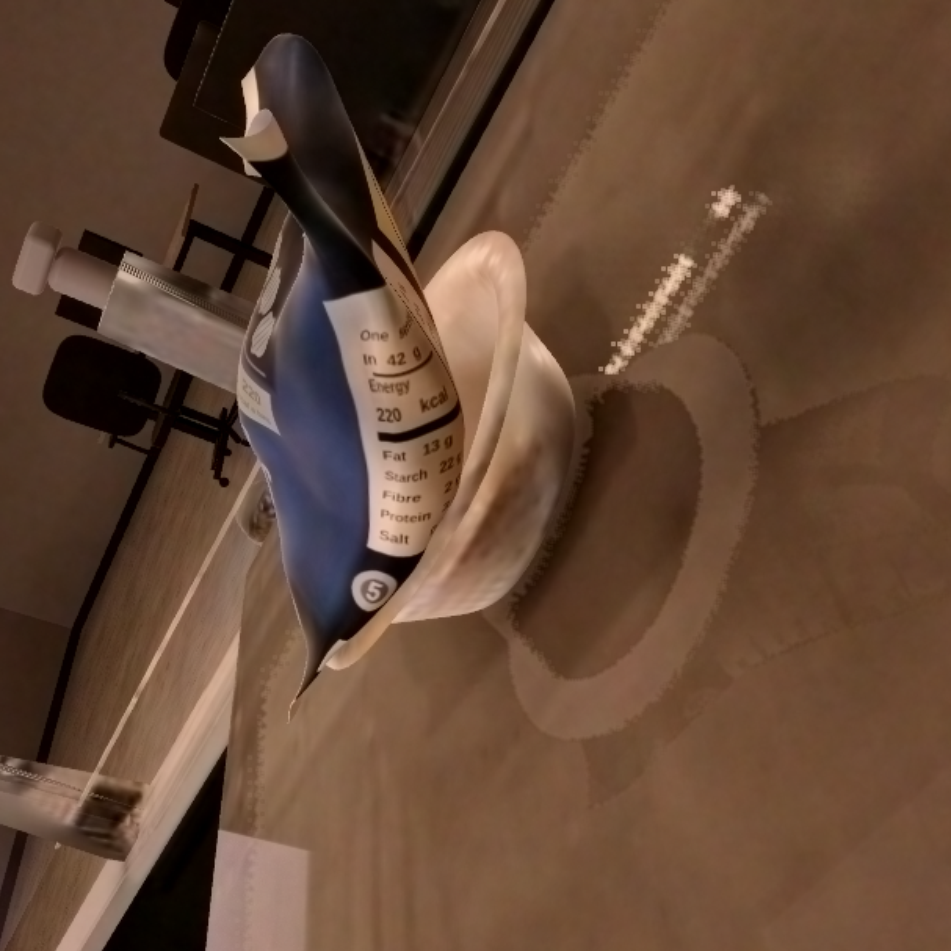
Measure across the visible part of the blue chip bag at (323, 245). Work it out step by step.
True size ≈ 15.5 cm
Edge pixels: (289, 33), (382, 607)
Size in the image = √((382 - 289)² + (607 - 33)²) = 581 px
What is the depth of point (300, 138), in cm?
30.0
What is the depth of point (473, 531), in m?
0.33
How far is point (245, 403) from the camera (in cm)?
31.9
